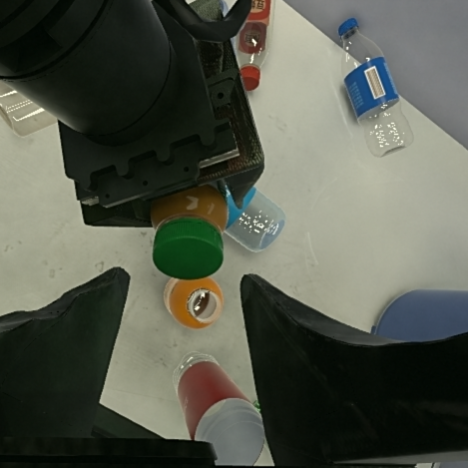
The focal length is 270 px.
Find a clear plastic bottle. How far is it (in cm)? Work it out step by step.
Position in the image: (369, 97)
Edges: (348, 29), (394, 152)
Apparent span = √((394 - 348)² + (152 - 29)²) = 131 px
Physical span ≈ 22.4 cm
Depth = focal length × physical span / apparent span = 270 × 22.4 / 131 = 46.2 cm
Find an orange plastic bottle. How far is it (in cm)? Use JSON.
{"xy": [202, 305], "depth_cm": 38.4}
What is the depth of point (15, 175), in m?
0.35
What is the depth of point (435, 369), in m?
0.04
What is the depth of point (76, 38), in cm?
7.1
